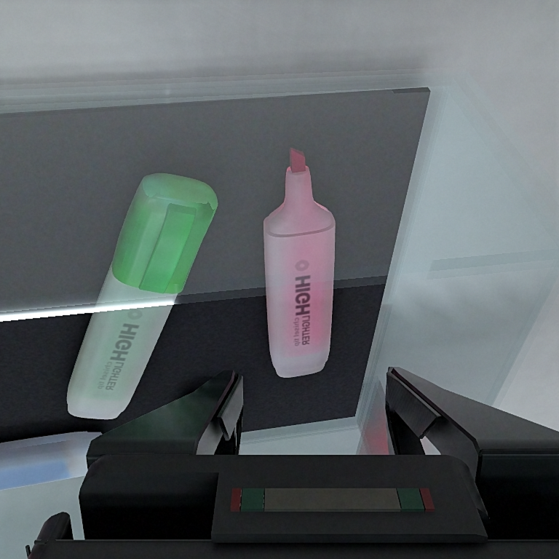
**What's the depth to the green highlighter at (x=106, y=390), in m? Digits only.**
0.252

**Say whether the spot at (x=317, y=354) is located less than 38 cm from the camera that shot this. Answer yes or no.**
yes

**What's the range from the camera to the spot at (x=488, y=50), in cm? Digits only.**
20.4

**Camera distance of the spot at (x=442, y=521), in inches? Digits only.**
4.1

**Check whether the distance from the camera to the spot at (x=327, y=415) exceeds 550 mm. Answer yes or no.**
no

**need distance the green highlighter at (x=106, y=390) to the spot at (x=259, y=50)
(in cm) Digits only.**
13.8

